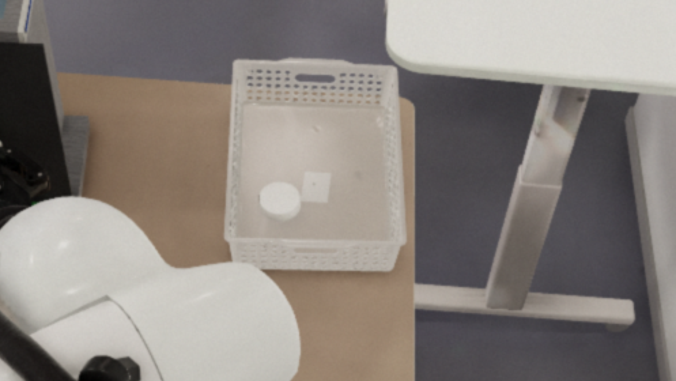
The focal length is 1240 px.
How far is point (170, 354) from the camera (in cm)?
79.3
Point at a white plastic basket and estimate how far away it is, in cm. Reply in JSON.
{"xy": [339, 206], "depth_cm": 157.1}
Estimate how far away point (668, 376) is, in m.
2.49
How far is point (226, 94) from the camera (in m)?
1.66
